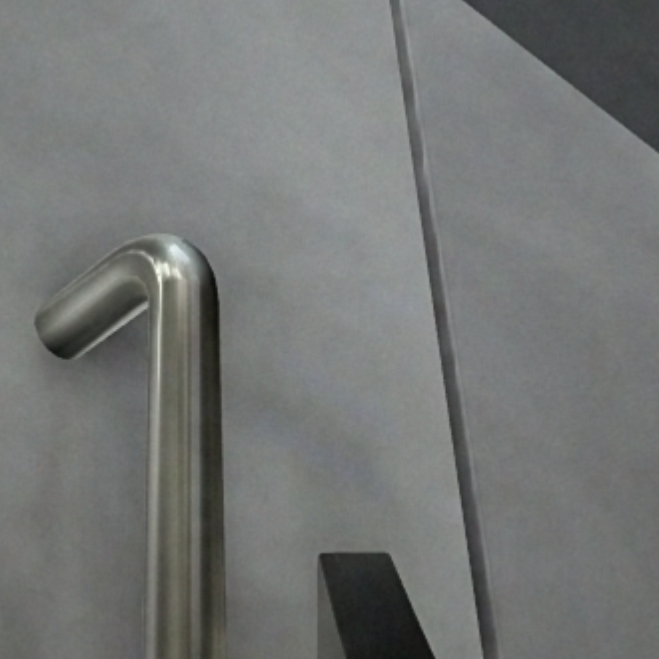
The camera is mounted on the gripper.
Camera-to-pixel x=114, y=24 range in centimeters? Answer in JSON. Answer: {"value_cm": 26.4}
Find the distance between pixel x=92, y=142 and the camera. In centimeters, please. Answer in JSON. Answer: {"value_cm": 24.2}
Between pixel x=62, y=600 and pixel x=4, y=136, which is nearer the lens? Answer in JSON. Answer: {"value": "pixel x=62, y=600"}
Determine whether pixel x=200, y=312 is positioned at a distance of less than 40 centimeters from the camera. Answer in JSON. Answer: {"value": true}
